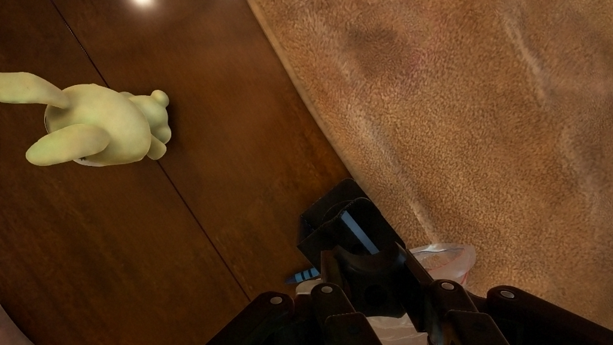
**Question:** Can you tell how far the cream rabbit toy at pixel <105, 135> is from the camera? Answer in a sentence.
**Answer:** The cream rabbit toy at pixel <105, 135> has a depth from the camera of 7.5 inches.

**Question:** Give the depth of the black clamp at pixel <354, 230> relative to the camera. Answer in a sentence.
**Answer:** The depth of the black clamp at pixel <354, 230> is 7.7 inches.

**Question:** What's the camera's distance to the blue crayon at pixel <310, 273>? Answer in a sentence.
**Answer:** The blue crayon at pixel <310, 273> appears at a camera distance of 11.8 inches.

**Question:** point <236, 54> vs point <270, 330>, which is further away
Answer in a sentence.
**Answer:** Depth comparison of point <236, 54> and point <270, 330>: the farther is point <236, 54>.

